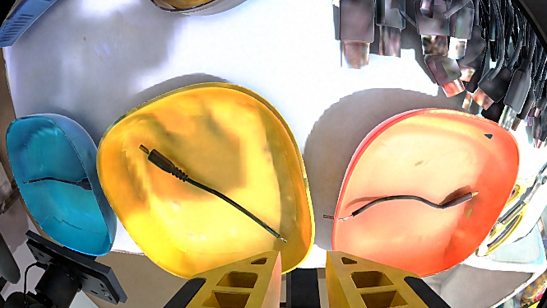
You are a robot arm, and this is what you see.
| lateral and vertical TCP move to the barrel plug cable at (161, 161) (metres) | left: 0.092, then up: 0.022 |
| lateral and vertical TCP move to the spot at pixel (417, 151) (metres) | right: 0.080, then up: 0.021 |
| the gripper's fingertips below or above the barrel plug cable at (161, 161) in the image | below |
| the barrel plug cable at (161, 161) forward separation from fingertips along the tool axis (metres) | 0.062 |
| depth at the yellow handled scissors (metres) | 0.183 |
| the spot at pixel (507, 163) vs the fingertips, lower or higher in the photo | higher |
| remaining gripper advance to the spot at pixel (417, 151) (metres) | 0.073 |
